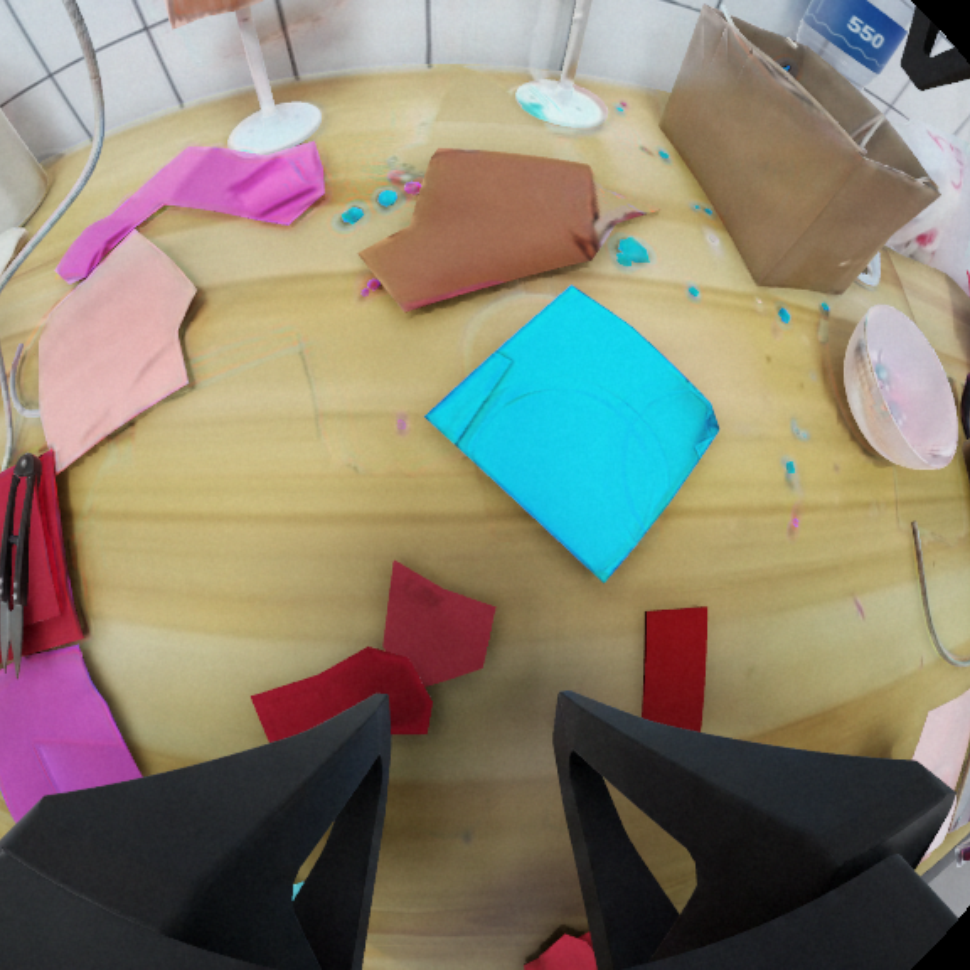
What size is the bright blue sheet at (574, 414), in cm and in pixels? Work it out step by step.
True span ≈ 9.1 cm
Edges: (501, 347), (670, 503)
Apparent span = √((670 - 501)² + (503 - 347)²) = 230 px
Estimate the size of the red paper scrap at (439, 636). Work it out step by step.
True span ≈ 3.8 cm
Edges: (387, 613), (484, 657)
Apparent span = √((484 - 387)² + (657 - 613)²) = 107 px
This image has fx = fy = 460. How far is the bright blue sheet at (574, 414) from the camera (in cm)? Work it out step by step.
Depth = focal length · true span / apparent span = 460 · 9.1 / 230 = 18.2 cm
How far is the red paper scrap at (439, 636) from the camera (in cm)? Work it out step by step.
Depth = focal length · true span / apparent span = 460 · 3.8 / 107 = 16.3 cm
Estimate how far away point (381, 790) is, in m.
0.074
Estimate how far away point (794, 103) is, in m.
0.120
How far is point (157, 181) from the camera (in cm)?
20.6
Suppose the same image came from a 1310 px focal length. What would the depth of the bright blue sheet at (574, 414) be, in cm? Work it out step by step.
Depth = focal length · true span / apparent span = 1310 · 9.1 / 230 = 51.8 cm
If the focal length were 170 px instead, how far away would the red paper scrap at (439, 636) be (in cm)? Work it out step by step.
Depth = focal length · true span / apparent span = 170 · 3.8 / 107 = 6.0 cm
